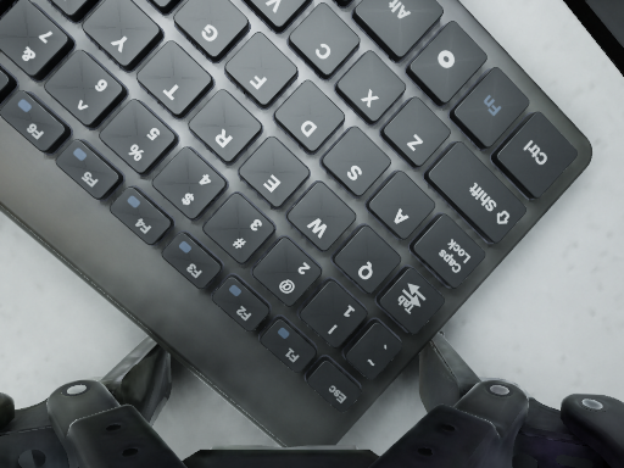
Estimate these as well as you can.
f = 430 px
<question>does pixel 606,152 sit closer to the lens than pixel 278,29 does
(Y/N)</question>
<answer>N</answer>
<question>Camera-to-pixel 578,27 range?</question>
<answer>Pixel 578,27 sits about 13.8cm away.</answer>
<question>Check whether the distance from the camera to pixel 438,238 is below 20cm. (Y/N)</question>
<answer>Y</answer>
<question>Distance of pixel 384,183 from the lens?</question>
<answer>Around 12.8cm.</answer>
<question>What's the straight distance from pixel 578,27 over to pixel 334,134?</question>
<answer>approx 8.7cm</answer>
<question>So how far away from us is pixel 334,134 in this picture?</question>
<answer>Its depth is about 12.7cm.</answer>
